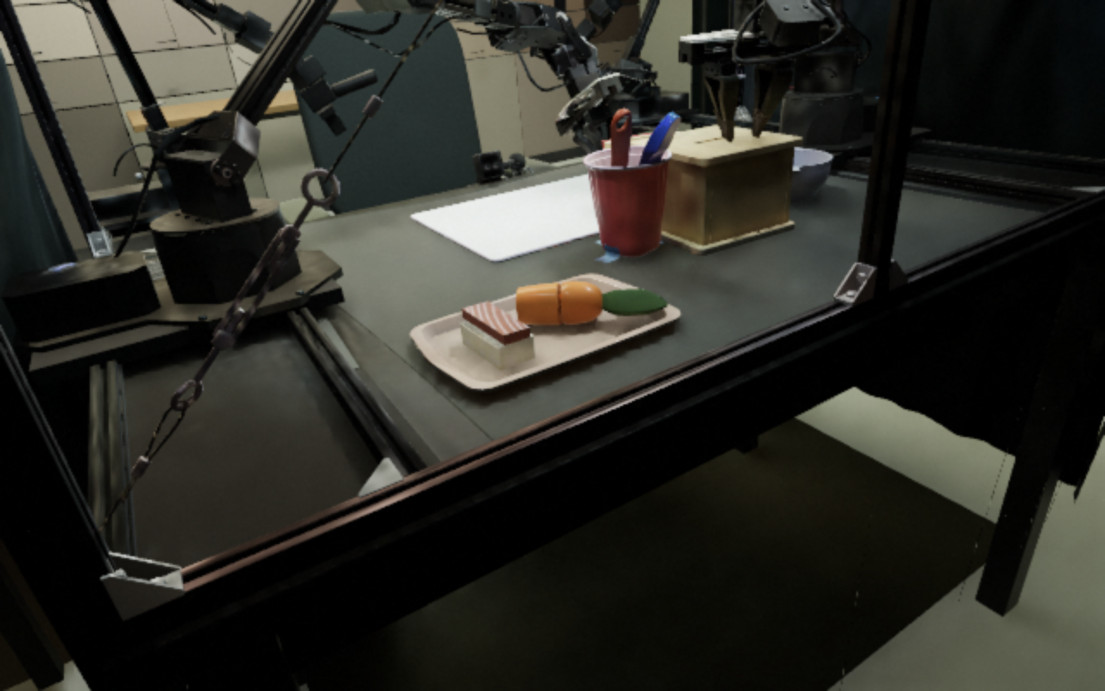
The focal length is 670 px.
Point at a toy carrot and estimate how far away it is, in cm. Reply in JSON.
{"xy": [632, 301], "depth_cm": 60.3}
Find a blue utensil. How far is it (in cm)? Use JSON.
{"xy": [658, 139], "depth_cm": 69.4}
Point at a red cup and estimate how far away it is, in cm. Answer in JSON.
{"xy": [622, 209], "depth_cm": 74.2}
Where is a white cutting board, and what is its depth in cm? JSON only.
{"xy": [536, 213], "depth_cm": 96.3}
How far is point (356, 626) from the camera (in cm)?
43.4
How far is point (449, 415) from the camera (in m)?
0.51
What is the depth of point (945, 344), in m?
1.23
